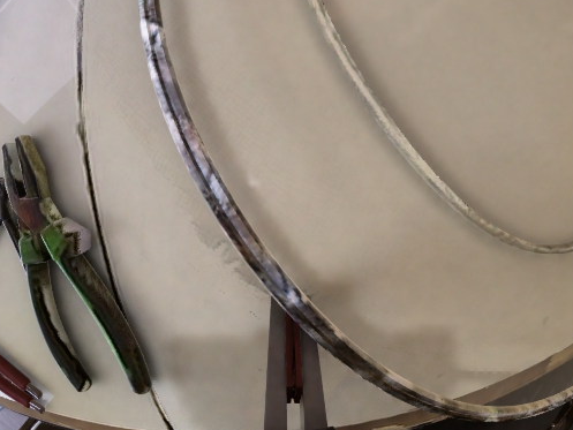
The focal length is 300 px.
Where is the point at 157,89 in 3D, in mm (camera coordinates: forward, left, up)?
(87, 42, 41)

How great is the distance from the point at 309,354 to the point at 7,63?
0.744ft

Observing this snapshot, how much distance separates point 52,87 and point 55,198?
6.1 centimetres

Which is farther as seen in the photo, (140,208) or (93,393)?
(93,393)

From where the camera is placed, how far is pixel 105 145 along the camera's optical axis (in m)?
0.125

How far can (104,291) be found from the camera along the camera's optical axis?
13.1 centimetres

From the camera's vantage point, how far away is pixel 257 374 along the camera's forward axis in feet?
0.494

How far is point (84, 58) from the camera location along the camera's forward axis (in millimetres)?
116

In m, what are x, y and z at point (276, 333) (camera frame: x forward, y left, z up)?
(0.105, 0.004, -0.043)

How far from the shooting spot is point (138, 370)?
0.442 feet

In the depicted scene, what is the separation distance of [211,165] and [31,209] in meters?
0.111

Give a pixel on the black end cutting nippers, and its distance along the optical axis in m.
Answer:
(0, 208), 0.119 m

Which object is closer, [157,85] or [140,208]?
[157,85]

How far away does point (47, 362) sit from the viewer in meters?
0.150

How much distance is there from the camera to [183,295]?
0.461 feet

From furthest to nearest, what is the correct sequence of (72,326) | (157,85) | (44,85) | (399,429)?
(399,429), (72,326), (44,85), (157,85)

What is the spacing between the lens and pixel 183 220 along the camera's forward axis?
0.438ft

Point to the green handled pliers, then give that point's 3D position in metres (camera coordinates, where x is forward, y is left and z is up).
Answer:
(28, 175), at (0.114, 0.131, 0.020)

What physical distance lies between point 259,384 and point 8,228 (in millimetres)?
173
